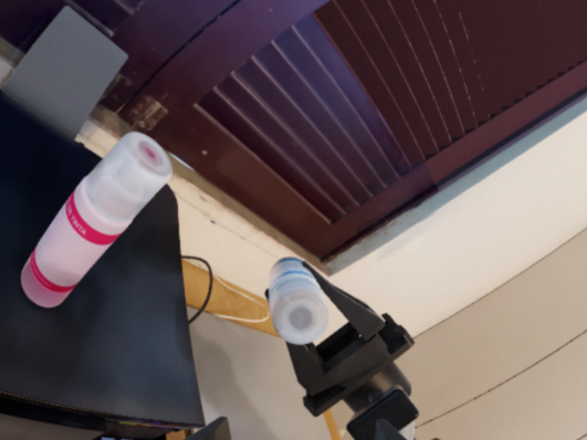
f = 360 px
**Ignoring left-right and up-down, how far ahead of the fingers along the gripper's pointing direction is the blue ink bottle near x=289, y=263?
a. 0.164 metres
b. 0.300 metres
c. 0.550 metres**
a.

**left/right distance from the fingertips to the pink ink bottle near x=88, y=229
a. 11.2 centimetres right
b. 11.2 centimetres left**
b.

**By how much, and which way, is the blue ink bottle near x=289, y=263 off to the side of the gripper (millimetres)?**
19 millimetres left

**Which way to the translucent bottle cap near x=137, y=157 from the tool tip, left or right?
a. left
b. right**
a.

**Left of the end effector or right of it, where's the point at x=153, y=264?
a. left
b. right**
a.

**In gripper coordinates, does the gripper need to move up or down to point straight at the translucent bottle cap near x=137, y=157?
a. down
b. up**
b.

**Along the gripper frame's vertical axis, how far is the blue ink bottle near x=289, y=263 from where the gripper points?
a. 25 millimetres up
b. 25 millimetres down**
a.

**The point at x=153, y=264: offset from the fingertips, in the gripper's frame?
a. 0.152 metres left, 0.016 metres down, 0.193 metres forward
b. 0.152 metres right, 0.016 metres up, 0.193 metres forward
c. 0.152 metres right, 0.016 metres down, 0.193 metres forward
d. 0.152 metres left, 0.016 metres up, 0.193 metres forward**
d.

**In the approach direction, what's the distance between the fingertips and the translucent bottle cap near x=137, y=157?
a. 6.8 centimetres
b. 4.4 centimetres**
b.

